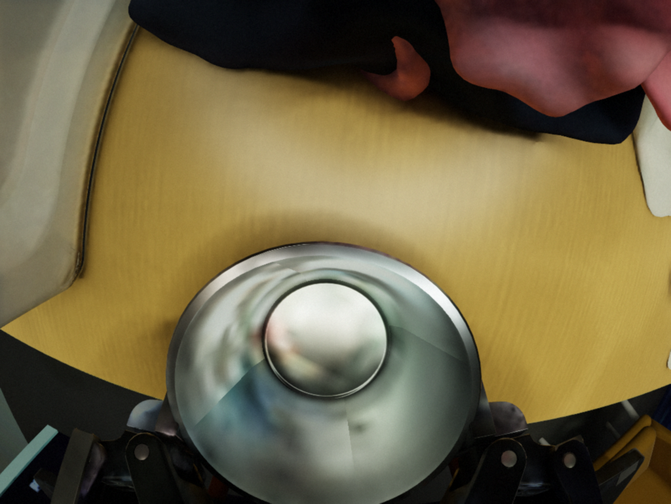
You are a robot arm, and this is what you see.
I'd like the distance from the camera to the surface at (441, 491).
Roughly 113.6 cm.
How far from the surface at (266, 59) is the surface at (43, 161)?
9.7 cm or so.
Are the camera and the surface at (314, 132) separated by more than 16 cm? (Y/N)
N
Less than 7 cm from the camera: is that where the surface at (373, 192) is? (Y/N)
N
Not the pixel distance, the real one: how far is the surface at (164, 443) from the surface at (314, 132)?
roughly 11.5 cm
